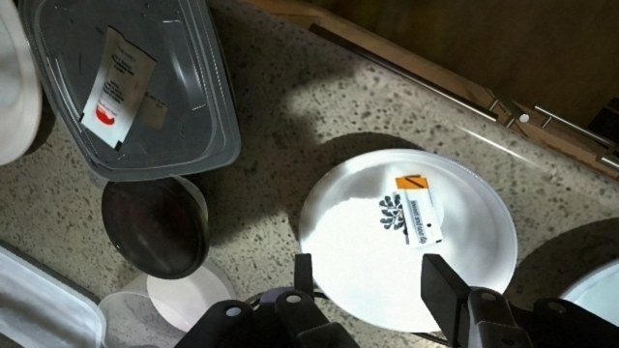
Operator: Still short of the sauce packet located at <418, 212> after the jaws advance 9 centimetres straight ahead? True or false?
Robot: True.
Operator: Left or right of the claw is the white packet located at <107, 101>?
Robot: Left.
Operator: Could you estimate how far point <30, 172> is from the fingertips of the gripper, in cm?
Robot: 44.1 centimetres.
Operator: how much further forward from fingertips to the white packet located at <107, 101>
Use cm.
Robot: 11.9 centimetres.
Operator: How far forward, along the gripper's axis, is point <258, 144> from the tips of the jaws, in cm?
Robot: 17.5 centimetres.
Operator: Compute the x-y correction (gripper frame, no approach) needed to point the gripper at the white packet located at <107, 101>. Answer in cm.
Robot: Left: 16.9 centimetres, then up: 7.9 centimetres.
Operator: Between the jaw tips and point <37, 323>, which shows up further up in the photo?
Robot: The jaw tips.
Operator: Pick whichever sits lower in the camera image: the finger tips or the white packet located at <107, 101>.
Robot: The finger tips.
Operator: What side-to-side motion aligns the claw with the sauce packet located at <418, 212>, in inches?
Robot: Right: 2.6 inches.
